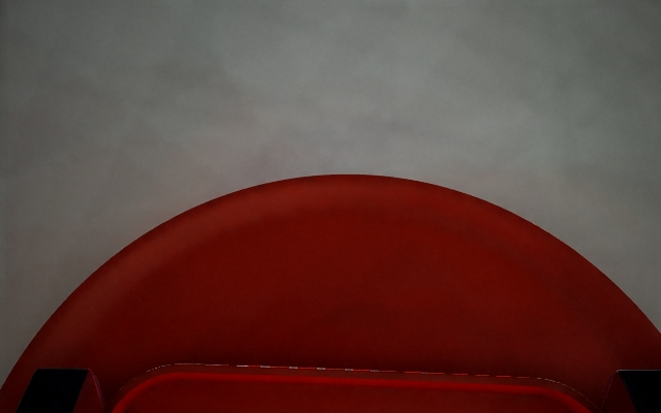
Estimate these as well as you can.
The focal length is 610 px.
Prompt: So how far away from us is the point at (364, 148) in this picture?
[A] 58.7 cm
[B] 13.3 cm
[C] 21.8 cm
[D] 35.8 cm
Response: C

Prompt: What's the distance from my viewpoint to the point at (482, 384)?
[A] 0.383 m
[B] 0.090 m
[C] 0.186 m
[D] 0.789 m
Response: B

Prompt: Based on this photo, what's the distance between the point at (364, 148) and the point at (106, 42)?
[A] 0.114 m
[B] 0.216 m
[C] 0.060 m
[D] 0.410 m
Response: A

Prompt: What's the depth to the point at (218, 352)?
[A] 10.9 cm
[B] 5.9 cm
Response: A

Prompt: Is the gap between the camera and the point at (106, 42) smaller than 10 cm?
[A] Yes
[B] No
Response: B

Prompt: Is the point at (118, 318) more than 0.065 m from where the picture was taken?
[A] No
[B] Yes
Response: B

